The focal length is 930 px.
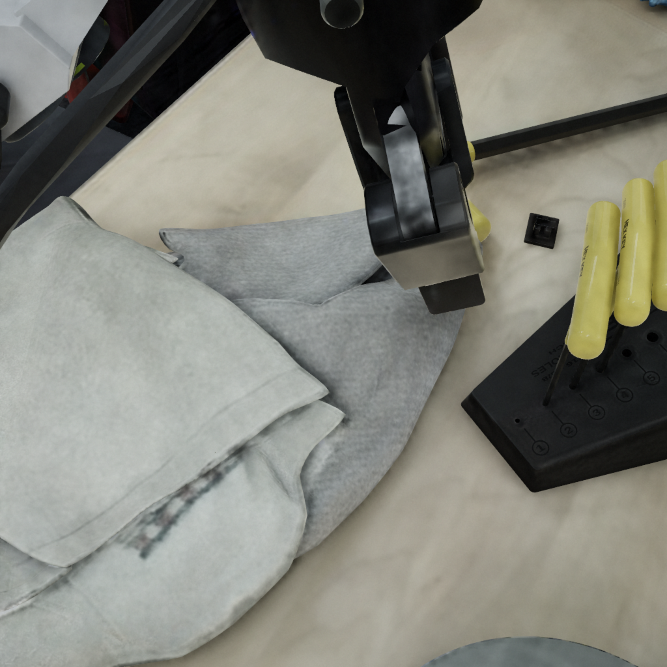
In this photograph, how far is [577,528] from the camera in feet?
1.37

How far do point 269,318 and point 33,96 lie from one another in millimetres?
227

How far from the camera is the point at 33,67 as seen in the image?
0.651 ft

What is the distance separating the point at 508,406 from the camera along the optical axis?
43.8cm

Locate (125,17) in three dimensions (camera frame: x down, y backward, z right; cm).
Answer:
(-60.9, -180.3, -40.2)

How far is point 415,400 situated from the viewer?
43.4cm

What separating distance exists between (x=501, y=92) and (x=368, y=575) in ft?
1.15

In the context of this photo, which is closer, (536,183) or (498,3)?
(536,183)

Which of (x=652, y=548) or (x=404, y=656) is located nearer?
(x=404, y=656)

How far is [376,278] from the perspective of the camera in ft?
1.63

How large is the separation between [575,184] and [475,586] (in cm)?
27.0

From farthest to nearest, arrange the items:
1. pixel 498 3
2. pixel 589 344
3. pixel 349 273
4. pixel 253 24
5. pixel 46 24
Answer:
1. pixel 498 3
2. pixel 349 273
3. pixel 589 344
4. pixel 253 24
5. pixel 46 24

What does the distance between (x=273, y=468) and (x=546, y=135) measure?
11.65 inches

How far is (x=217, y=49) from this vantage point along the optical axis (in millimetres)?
1766

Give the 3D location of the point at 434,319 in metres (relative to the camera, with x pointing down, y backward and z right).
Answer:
(-0.007, -0.442, 0.048)

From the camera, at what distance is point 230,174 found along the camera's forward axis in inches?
21.75

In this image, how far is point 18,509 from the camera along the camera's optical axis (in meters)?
0.36

